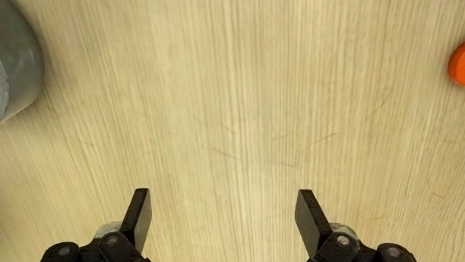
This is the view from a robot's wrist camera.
- Estimate the gripper-frame move that brings the fingertips to the grey tape roll.
- I'd say 13.1 cm left, 7.9 cm up and 3.2 cm forward.
- Which way should I jog the tool to line it up with the surface at (130, 58), left or right?
- From what I can see, left.
- Measure the sideways offset of the surface at (227, 174) from the jaws.
- Roughly 0.8 cm right for the surface at (227, 174).
- Measure how far the surface at (130, 58) sits above or below the gripper's centerline in the wrist view.
- 6.3 cm up relative to the gripper axis.
